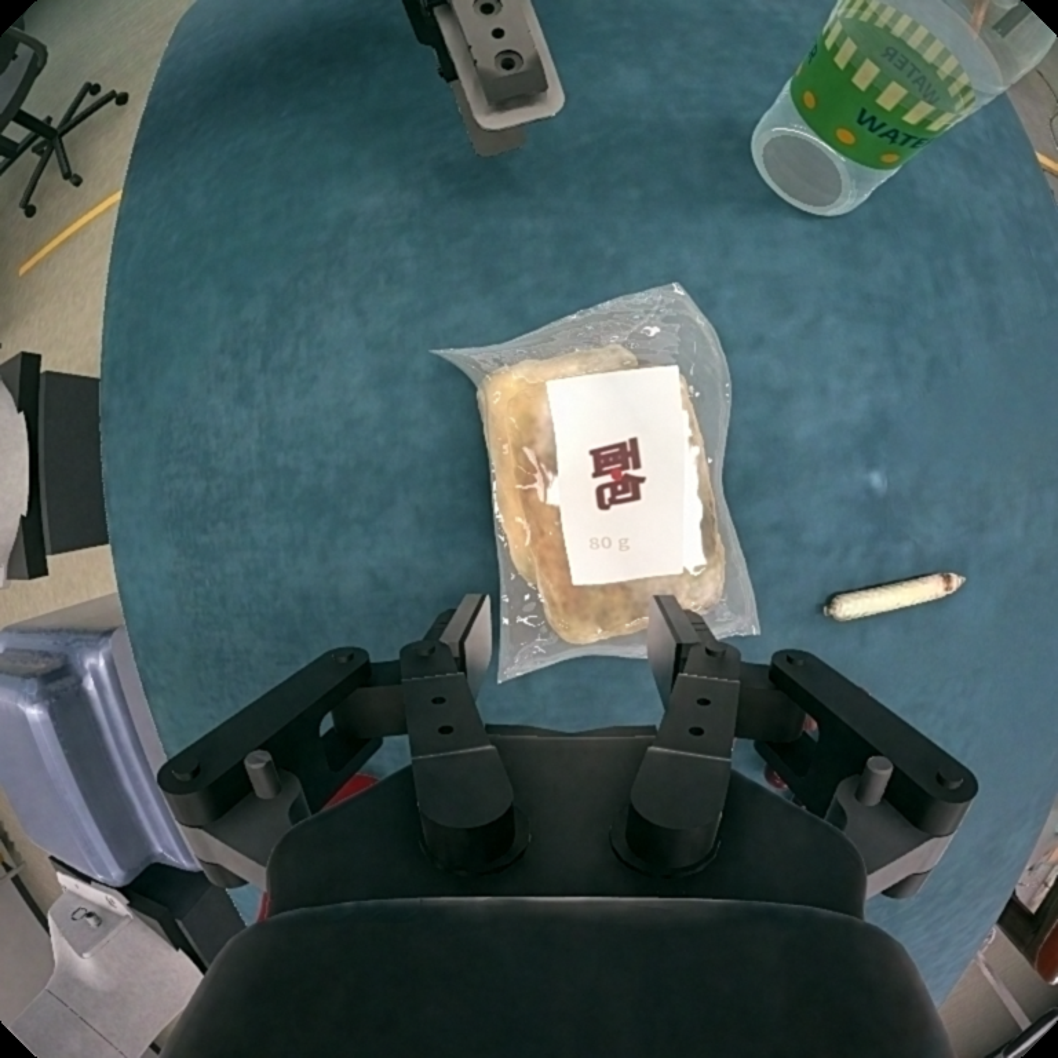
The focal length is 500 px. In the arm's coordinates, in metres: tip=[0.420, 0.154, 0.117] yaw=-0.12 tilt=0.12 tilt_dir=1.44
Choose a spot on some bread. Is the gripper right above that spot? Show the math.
Bread: at (612, 416)
Where the gripper would land: (569, 609)
Offset right in the image ≈ 0.014 m
Offset up in the image ≈ 0.066 m
Image right, in the arm's axes = (cos(yaw), sin(yaw)) = (cos(-0.12), sin(-0.12)) = (0.993, -0.120)
Image up, in the arm's axes = (-sin(yaw), cos(yaw)) = (0.120, 0.993)
Move = offset right × image right + offset up × image up = 0.014 × (0.993, -0.120) + 0.066 × (0.120, 0.993) = (0.022, 0.064) m
Goal = tip + move = (0.420, 0.154) + (0.022, 0.064) = (0.442, 0.218) m
Length of the move = √(0.022² + 0.064²) = 0.068 m
Lined up (within 0.02 m)? 0.068 ≥ 0.02, so no
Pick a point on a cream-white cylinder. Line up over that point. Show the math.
Cream-white cylinder: at (854, 609)
Where the gripper would land: (569, 609)
Offset right in the image ≈ 0.138 m
Offset up in the image ≈ -0.014 m
Image right, in the arm's axes = (cos(yaw), sin(yaw)) = (cos(-0.12), sin(-0.12)) = (0.993, -0.120)
Image up, in the arm's axes = (-sin(yaw), cos(yaw)) = (0.120, 0.993)
Move = offset right × image right + offset up × image up = 0.138 × (0.993, -0.120) + (-0.014) × (0.120, 0.993) = (0.135, -0.030) m
Goal = tip + move = (0.420, 0.154) + (0.135, -0.030) = (0.555, 0.124) m
Length of the move = √(0.135² + (-0.030)²) = 0.138 m
Already lined up (within 0.02 m)? 0.138 ≥ 0.02, so no
